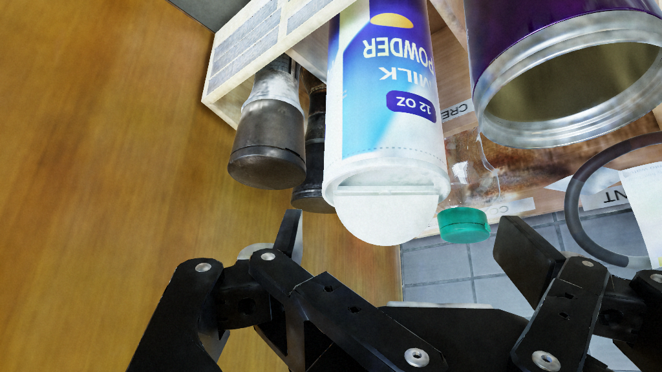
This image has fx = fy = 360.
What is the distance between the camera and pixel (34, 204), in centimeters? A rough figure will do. About 21 centimeters
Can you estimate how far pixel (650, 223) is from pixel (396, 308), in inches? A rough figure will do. About 9 inches
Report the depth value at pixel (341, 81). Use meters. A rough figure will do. About 0.23 meters
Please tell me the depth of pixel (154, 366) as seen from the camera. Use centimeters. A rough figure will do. About 7 centimeters
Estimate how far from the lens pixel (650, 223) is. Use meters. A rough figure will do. About 0.23 meters
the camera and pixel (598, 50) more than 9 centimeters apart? Yes
